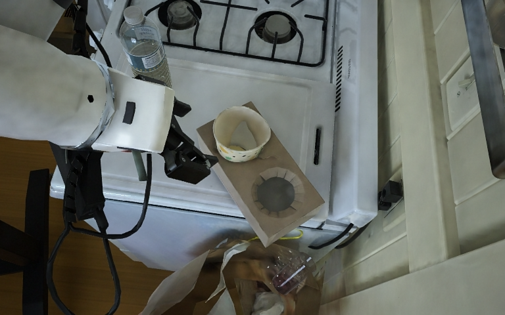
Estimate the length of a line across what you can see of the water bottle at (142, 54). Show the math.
Physical size ≈ 6.2 cm
Edges: (127, 59), (164, 49)
Size in pixels = √((164 − 127)² + (59 − 49)²) = 38 px
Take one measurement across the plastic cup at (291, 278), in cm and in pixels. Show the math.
Physical size ≈ 4.6 cm
Edges: (283, 268), (297, 285)
Size in pixels = √((297 − 283)² + (285 − 268)²) = 22 px
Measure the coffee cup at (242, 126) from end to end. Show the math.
Physical size ≈ 9.0 cm
Edges: (223, 156), (254, 110)
Size in pixels = √((254 − 223)² + (156 − 110)²) = 55 px
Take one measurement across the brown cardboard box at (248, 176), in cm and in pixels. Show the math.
Physical size ≈ 12.0 cm
Edges: (227, 191), (286, 151)
Size in pixels = √((286 − 227)² + (191 − 151)²) = 71 px
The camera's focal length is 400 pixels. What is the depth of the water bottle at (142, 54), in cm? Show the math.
Depth = focal length × physical size / size in pixels = 400 × 6.2 / 38 = 65.3 cm
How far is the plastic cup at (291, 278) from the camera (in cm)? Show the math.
Depth = focal length × physical size / size in pixels = 400 × 4.6 / 22 = 83.6 cm
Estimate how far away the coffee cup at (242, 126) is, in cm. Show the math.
Depth = focal length × physical size / size in pixels = 400 × 9.0 / 55 = 65.5 cm
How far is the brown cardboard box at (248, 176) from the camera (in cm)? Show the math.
Depth = focal length × physical size / size in pixels = 400 × 12.0 / 71 = 67.6 cm
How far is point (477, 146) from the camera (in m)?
0.428
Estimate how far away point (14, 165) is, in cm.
172.5
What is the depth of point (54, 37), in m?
2.005
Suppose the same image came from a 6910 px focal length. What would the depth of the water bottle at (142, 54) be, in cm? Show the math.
Depth = focal length × physical size / size in pixels = 6910 × 6.2 / 38 = 1127.4 cm
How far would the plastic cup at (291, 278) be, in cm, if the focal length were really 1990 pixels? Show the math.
Depth = focal length × physical size / size in pixels = 1990 × 4.6 / 22 = 416.1 cm
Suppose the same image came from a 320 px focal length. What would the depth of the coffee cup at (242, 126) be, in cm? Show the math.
Depth = focal length × physical size / size in pixels = 320 × 9.0 / 55 = 52.4 cm
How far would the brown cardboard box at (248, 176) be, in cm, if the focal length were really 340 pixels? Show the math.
Depth = focal length × physical size / size in pixels = 340 × 12.0 / 71 = 57.5 cm
